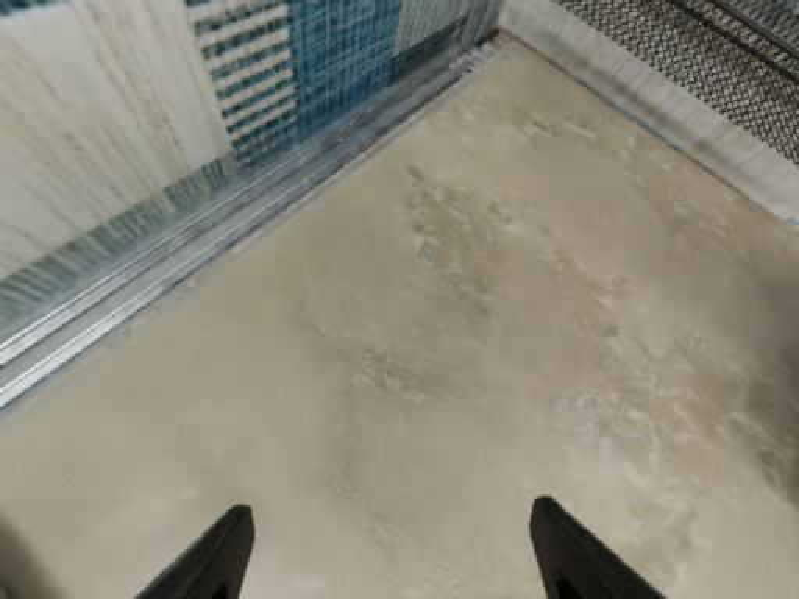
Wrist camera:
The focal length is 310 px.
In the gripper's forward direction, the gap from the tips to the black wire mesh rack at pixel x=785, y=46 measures 17.6 cm.
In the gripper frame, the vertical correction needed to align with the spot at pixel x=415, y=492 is 7.6 cm down.
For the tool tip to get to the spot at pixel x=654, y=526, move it 16.4 cm right, 11.4 cm down and 7.3 cm forward.
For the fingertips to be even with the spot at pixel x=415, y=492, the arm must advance 7.1 cm.
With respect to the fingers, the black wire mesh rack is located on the right.
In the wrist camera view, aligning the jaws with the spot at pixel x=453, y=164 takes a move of 5.7 cm right and 10.9 cm up.
